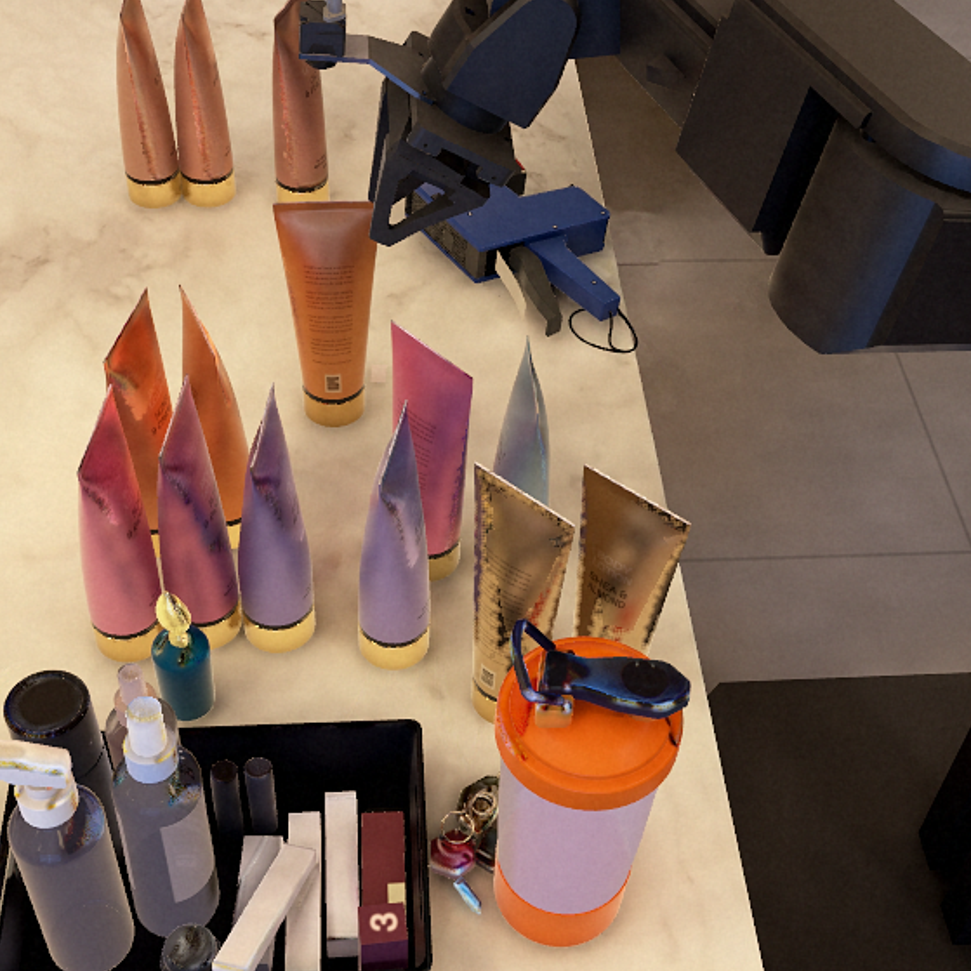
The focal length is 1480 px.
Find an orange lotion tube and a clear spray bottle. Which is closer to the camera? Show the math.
Orange lotion tube: at (318, 285), depth ≈ 105.1 cm
Clear spray bottle: at (151, 825), depth ≈ 76.0 cm
Comparison: 76.0 < 105.1
Closer: clear spray bottle
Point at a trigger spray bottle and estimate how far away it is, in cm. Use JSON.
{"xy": [72, 886], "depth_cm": 75.3}
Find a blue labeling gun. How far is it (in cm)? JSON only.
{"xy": [567, 217], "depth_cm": 128.2}
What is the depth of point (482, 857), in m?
0.89
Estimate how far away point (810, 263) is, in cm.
63.3
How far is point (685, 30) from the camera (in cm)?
72.3
